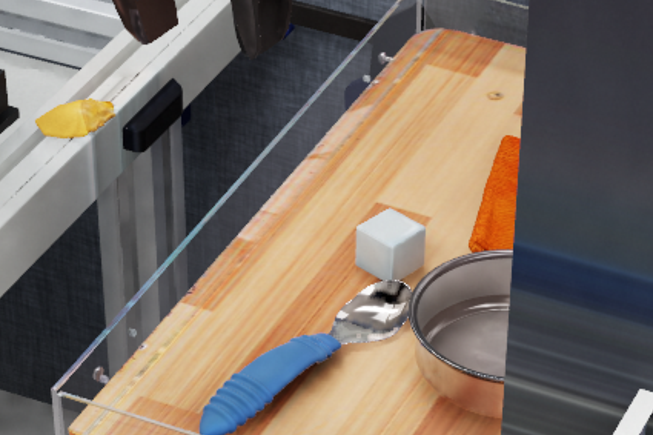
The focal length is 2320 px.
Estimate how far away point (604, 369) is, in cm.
88.2
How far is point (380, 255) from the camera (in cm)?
111.4
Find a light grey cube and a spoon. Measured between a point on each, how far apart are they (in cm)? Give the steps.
Light grey cube: pixel (383, 239), depth ≈ 110.9 cm
Spoon: pixel (369, 323), depth ≈ 109.4 cm
Difference in the image plane ≈ 4.1 cm
Depth difference = 110.9 − 109.4 = 1.5 cm
Straight-line distance = √(difference in the image plane² + depth difference²) = √(4.1² + 1.5²) = 4.4 cm
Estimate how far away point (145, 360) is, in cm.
106.8
